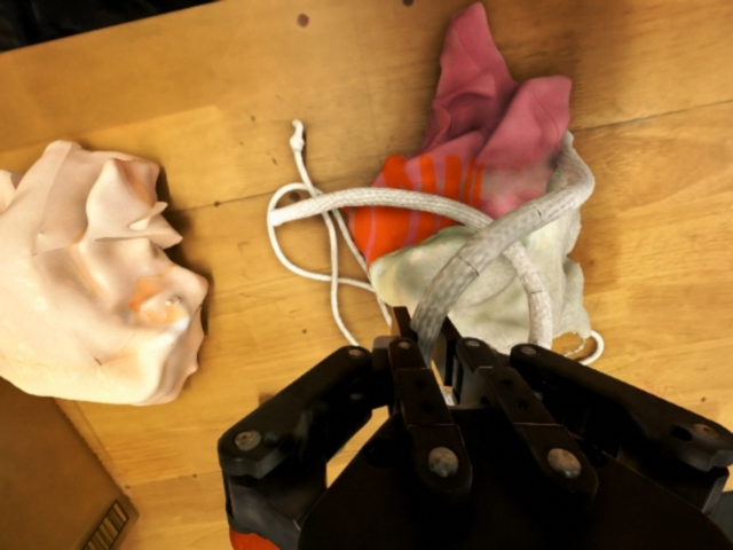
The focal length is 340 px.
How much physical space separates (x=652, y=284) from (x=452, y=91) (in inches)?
10.55

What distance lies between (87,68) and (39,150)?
0.084 m

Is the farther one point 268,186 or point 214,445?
point 214,445

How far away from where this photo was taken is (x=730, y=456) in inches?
3.19

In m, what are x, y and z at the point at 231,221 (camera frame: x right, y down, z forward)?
(-0.122, -0.048, 0.309)

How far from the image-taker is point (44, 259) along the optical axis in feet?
0.722

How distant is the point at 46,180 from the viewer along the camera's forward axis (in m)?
0.243

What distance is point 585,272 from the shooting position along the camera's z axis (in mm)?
325

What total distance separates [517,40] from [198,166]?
0.911 feet

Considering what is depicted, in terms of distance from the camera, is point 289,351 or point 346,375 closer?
point 346,375

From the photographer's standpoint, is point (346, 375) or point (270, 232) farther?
point (270, 232)

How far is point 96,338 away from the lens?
246 millimetres

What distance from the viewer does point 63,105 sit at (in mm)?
278

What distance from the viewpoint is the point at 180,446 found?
39.5cm

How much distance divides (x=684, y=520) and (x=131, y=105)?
0.380 meters

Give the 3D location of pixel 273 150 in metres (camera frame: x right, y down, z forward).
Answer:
(-0.079, -0.106, 0.289)

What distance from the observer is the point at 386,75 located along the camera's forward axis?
27.1cm
